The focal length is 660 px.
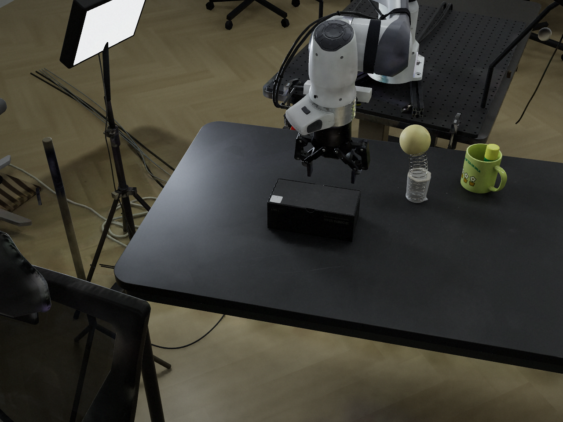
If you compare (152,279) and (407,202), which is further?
(407,202)

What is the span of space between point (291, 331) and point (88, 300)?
129.7cm

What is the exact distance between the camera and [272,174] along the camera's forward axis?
1721mm

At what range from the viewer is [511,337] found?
1290 millimetres

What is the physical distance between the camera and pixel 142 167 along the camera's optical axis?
304.4 centimetres

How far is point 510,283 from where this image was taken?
4.620 feet

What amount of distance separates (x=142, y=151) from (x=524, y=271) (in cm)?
209.4

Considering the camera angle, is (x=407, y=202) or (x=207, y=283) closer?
(x=207, y=283)

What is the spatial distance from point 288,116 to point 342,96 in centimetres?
11.0

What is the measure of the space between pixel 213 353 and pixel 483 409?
86.5cm

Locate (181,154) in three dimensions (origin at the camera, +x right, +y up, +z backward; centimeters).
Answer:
(-47.0, 26.9, -313.5)

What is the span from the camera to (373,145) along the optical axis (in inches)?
72.24

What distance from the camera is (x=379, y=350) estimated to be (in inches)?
86.78

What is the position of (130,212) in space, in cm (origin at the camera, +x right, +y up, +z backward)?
(-52.0, -0.4, -228.8)

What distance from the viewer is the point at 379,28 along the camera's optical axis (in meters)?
1.19

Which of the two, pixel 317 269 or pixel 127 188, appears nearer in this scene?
pixel 317 269

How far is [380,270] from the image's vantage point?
1.44m
